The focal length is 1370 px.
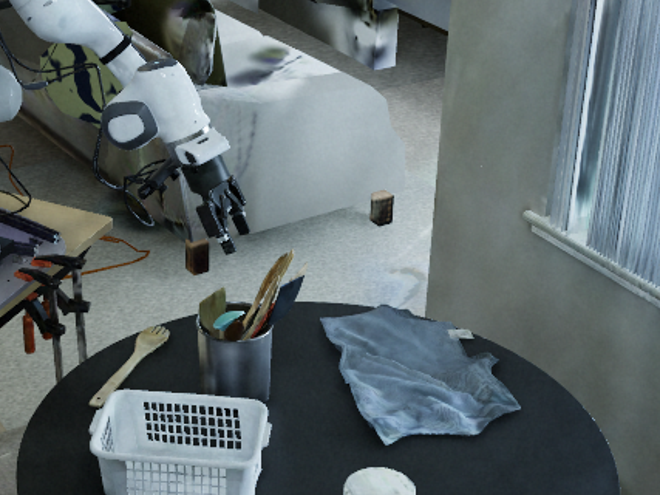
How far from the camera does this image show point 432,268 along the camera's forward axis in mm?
3445

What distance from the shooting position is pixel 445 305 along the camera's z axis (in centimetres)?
343.2

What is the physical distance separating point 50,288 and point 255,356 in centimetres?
47.0

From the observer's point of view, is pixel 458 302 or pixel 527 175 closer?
pixel 527 175

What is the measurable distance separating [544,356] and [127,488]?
1217mm

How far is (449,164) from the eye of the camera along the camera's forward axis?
3286 millimetres

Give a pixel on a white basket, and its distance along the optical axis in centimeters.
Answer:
(226, 486), 225.3 centimeters

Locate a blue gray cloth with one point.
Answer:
[430, 384]

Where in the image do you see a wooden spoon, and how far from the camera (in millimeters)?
(272, 273), 2521 millimeters

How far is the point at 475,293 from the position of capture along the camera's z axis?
331.7 cm

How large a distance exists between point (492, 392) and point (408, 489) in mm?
624

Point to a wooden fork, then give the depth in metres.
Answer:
[152, 342], 2.739 metres

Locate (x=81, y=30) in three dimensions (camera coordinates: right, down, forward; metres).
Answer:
(-0.423, -0.369, 2.323)

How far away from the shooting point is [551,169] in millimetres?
2986

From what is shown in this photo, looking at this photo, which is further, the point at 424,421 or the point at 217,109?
the point at 217,109

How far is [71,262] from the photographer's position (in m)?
2.749

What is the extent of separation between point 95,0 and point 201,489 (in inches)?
49.34

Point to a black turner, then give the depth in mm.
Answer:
[278, 313], 2450 mm

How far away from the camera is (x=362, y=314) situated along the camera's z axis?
286.4 centimetres

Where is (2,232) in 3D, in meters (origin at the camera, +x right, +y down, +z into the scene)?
(-0.691, -0.031, 2.879)

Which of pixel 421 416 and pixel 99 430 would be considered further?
pixel 421 416

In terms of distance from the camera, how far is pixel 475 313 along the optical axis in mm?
3336
